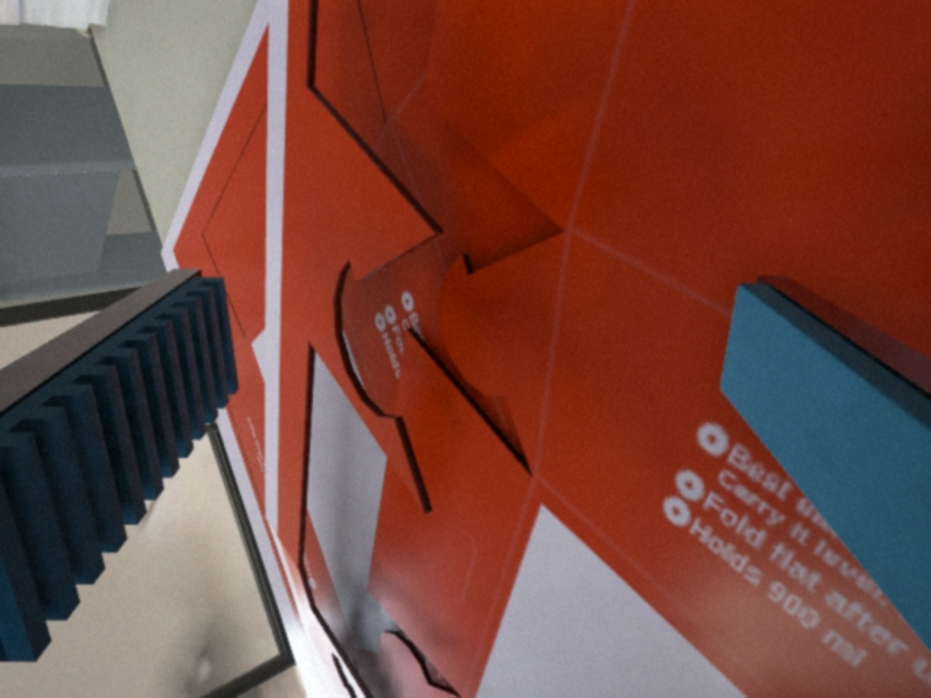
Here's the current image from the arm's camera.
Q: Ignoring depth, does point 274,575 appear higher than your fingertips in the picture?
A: No
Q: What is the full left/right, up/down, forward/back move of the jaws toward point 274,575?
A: 4.7 in to the left, then 9.8 in down, then 9.2 in forward
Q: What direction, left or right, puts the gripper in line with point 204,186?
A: Left
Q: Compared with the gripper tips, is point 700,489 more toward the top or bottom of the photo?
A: Bottom
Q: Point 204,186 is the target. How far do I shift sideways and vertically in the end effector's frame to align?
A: 5.5 in to the left, then 0.8 in down
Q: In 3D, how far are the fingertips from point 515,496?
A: 4.4 in
